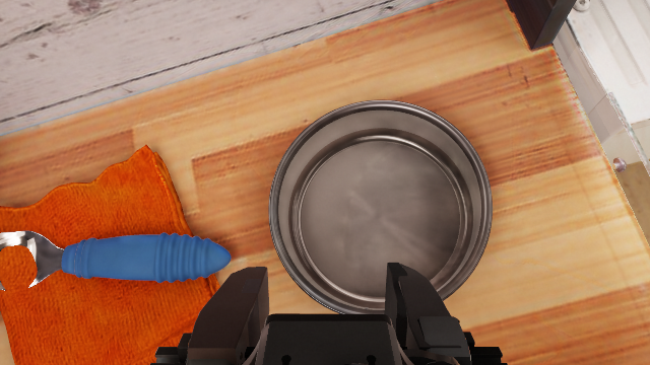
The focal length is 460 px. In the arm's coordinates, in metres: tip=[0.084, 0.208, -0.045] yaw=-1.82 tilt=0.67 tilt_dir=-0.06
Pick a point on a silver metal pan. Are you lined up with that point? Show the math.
Silver metal pan: pixel (342, 183)
Where the gripper would land if lowered vertically: (341, 292)
Gap right in the image: about 0.000 m
Gap up in the image: about 0.055 m
Image right, in the arm's axes = (cos(yaw), sin(yaw)) = (cos(-1.82), sin(-1.82)) = (-0.247, -0.969)
Image up, in the arm's axes = (-sin(yaw), cos(yaw)) = (0.969, -0.247)
Move = gap right * image right + gap up * image up = 0.000 * (-0.247, -0.969) + 0.055 * (0.969, -0.247) = (0.053, -0.014) m
Goal = tip + move = (0.084, 0.208) + (0.053, -0.014) = (0.137, 0.194) m
Length of the move = sqrt(0.053^2 + (-0.014)^2) = 0.055 m
Lined up (within 0.02 m)? 0.055 >= 0.02, so no
